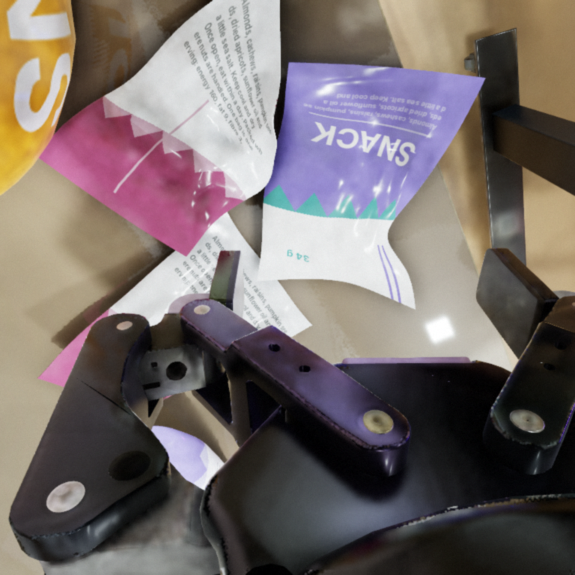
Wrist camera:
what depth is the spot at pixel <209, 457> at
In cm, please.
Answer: Around 24.9 cm.
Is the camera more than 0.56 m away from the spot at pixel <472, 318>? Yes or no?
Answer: no
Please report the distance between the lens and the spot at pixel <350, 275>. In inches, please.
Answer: Somewhere near 8.4 in.
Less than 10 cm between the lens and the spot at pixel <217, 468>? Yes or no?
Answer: no
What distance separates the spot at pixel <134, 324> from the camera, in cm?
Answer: Somewhere near 11.0 cm.
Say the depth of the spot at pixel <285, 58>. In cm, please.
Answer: The camera is 17.5 cm from the spot at pixel <285, 58>.
